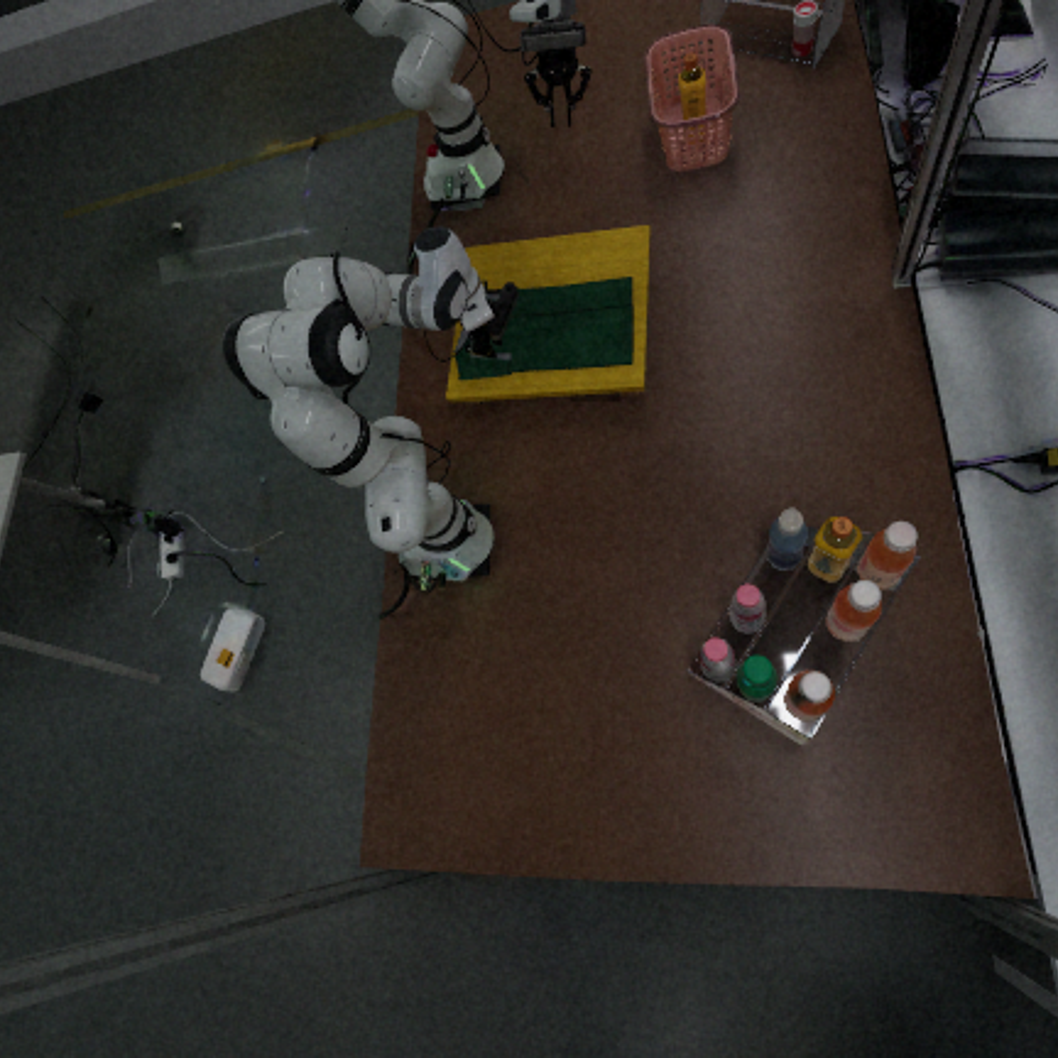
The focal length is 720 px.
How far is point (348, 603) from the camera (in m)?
2.461
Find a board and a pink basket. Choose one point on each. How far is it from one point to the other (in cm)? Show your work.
Board: at (530, 260), depth ≈ 173.5 cm
Pink basket: at (721, 37), depth ≈ 169.1 cm
Offset across the image ≈ 67.9 cm
Depth offset = 173.5 - 169.1 = 4.4 cm
Total distance = sqrt(offset across the image^2 + depth offset^2) = sqrt(67.9^2 + 4.4^2) = 68.0 cm
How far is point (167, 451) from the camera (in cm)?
290.3
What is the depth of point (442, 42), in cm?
159.7
